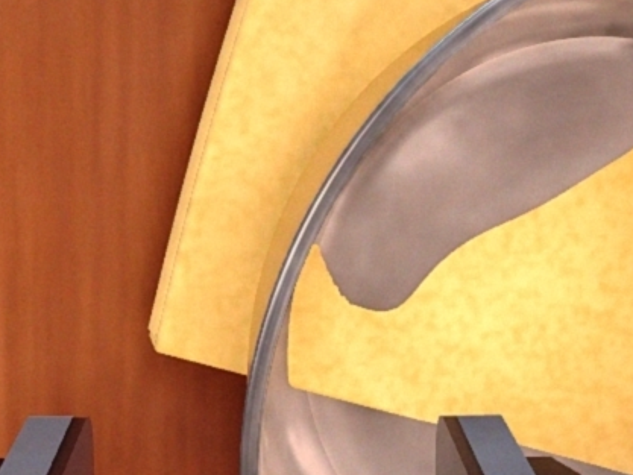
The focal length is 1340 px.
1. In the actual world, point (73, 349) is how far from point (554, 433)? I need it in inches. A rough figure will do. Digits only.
3
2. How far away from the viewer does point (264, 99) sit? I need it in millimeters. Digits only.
177
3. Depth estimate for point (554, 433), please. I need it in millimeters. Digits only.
198
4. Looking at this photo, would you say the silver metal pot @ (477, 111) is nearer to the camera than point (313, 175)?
no
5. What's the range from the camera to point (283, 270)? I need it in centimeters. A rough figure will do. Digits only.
13
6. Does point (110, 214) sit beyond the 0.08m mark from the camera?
yes
